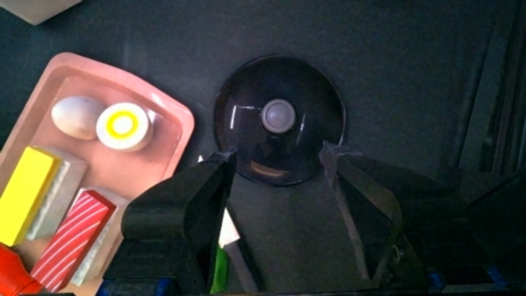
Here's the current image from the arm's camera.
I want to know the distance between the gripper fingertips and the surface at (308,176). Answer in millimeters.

I estimate 69mm.

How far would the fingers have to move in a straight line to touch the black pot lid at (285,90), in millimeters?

The gap is 74mm.

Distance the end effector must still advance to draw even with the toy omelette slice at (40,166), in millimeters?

Around 26mm forward.

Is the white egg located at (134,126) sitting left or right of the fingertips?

That's left.

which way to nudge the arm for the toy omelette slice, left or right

Looks like left.

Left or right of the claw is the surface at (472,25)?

Easy: right.

